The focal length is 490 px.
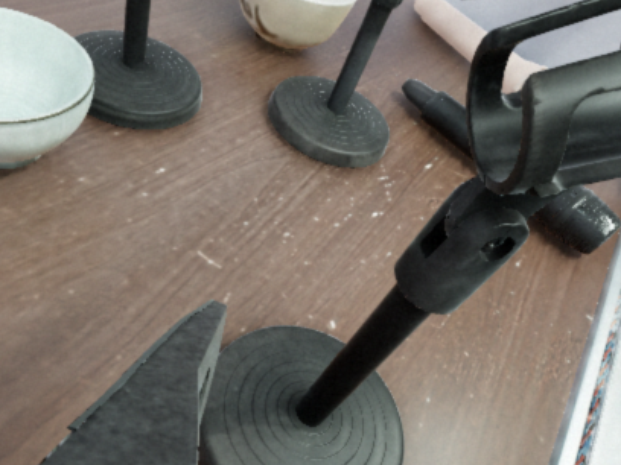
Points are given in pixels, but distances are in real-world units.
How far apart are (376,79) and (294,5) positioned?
130mm

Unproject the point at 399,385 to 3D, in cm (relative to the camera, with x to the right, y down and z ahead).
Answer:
(5.3, 9.5, 29.8)

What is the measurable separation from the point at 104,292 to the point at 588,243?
0.39 metres

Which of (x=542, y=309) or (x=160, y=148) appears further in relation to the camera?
(x=542, y=309)

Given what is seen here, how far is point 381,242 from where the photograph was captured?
0.38 m

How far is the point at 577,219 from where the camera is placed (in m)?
0.44

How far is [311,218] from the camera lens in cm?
37.4

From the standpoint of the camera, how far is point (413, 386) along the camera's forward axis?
30.1cm

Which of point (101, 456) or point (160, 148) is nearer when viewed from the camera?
point (101, 456)

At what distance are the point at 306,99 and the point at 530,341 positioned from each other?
0.866 feet

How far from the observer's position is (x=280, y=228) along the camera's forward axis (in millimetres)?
355

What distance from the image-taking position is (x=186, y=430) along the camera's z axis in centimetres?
5.9

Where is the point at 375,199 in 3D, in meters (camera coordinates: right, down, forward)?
(0.050, -0.022, 0.417)

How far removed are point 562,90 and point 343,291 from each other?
242 millimetres

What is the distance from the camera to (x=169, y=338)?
0.273 ft

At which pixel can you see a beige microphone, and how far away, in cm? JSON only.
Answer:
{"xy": [451, 29], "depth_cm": 67.0}

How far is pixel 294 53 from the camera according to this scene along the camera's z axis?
21.10 inches
